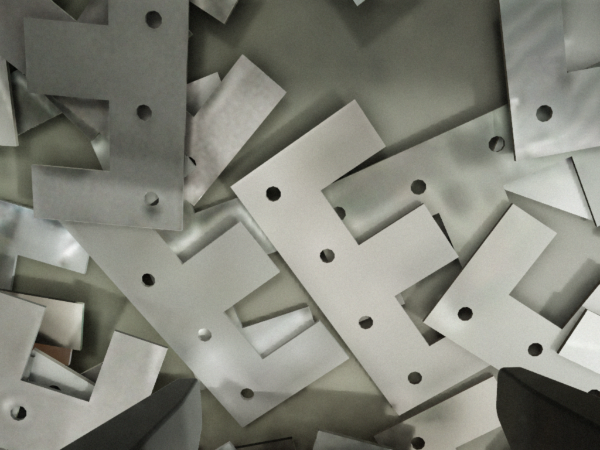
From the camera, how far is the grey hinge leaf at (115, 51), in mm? 160 mm
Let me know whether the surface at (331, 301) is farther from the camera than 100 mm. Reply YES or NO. YES
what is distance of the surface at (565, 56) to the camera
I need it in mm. 158 mm
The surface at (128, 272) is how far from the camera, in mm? 182 mm
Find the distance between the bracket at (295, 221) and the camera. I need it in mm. 176 mm
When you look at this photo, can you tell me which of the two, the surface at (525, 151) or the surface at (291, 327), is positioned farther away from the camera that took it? the surface at (291, 327)
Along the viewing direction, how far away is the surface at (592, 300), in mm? 176 mm
